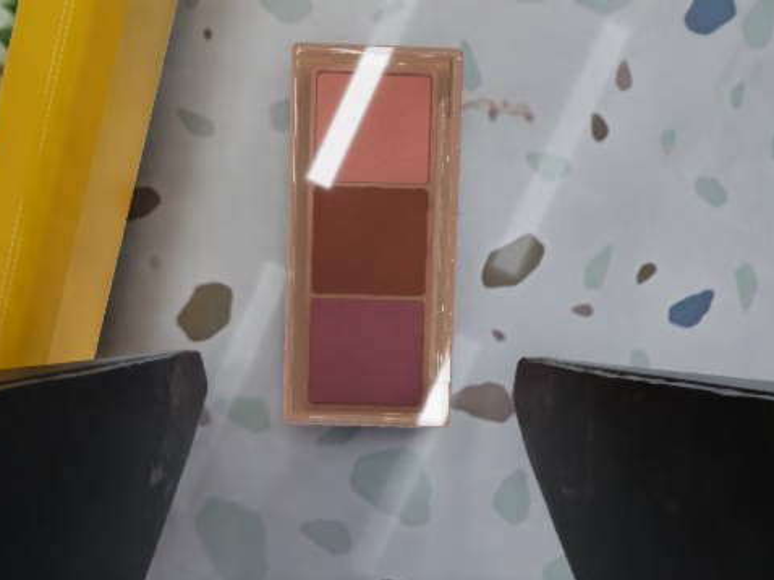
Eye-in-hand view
Input: Tell me how far into the scene the long palette sits, measured from the camera.
Output: ~13.3 cm
Input: Tell me how wide the long palette is.
Output: ~4.6 cm
Input: The long palette, length end to end?
Output: ~10.3 cm
